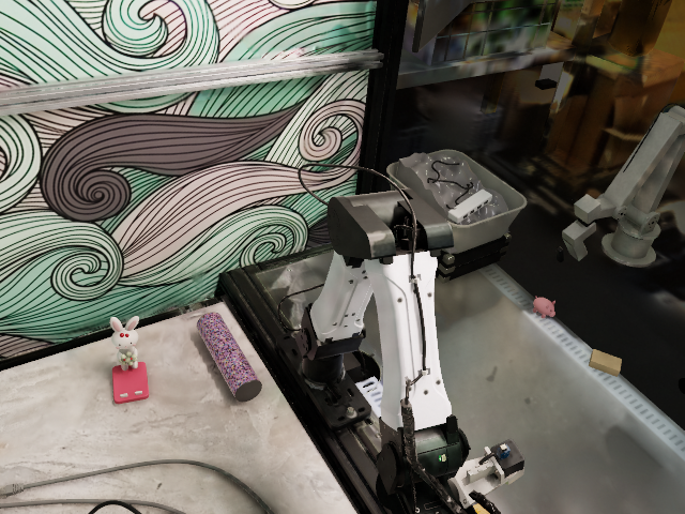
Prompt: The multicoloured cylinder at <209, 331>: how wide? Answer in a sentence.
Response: I'd estimate 4.3cm.

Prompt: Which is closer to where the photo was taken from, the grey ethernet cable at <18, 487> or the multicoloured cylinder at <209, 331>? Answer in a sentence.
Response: It's the grey ethernet cable.

